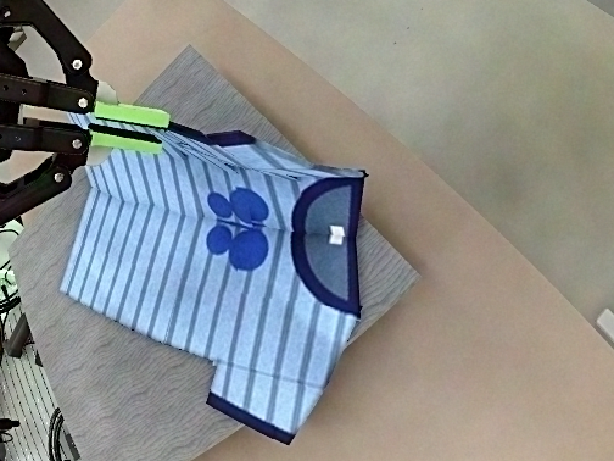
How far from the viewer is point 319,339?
405 mm

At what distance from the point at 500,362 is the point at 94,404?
0.47m

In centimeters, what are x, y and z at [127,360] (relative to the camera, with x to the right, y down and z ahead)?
(-20.6, 16.3, 48.1)

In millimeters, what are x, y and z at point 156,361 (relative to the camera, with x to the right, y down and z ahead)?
(-164, 155, 467)

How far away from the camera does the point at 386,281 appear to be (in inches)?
15.77

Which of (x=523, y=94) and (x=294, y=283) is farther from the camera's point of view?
(x=523, y=94)

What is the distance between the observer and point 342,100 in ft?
1.84

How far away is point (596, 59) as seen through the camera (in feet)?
4.10

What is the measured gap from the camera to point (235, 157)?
0.912 ft

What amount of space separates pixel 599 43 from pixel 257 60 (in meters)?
1.36

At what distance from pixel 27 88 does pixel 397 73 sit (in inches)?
60.46

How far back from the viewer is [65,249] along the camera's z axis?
0.56 metres

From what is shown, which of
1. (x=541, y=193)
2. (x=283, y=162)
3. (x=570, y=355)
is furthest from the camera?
(x=541, y=193)

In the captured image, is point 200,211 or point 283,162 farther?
point 200,211

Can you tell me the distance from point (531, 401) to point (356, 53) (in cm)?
149.4

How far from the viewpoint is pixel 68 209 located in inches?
22.86

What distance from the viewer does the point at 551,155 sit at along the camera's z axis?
1.27 meters
